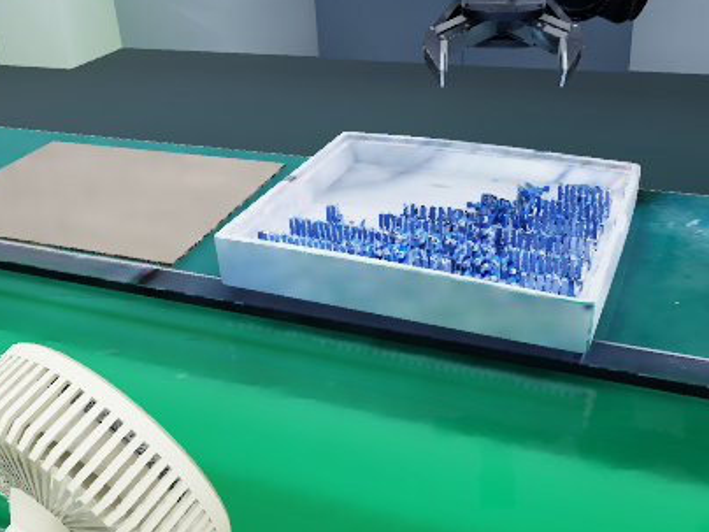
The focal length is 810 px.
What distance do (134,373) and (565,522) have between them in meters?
0.409

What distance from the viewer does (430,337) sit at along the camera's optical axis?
2.515 ft

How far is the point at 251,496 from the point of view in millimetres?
618

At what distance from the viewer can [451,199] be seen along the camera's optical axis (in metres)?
0.967

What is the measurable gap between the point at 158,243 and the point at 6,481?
23.27 inches

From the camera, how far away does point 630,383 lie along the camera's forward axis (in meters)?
0.708

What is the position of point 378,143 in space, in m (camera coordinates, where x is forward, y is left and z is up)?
(1.064, -0.031, 0.163)

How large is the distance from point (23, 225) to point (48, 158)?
0.803ft

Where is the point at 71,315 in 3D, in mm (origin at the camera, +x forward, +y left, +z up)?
(862, 303, -52)

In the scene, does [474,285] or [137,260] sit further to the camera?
[137,260]

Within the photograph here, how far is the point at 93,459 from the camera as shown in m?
0.343

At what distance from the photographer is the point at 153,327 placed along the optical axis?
83.2cm

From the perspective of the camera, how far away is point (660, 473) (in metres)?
0.616

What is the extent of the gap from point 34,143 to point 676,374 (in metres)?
1.060

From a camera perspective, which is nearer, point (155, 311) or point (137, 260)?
point (155, 311)

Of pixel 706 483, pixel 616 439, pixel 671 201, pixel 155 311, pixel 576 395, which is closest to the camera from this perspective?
pixel 706 483

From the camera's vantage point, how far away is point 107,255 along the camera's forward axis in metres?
0.947
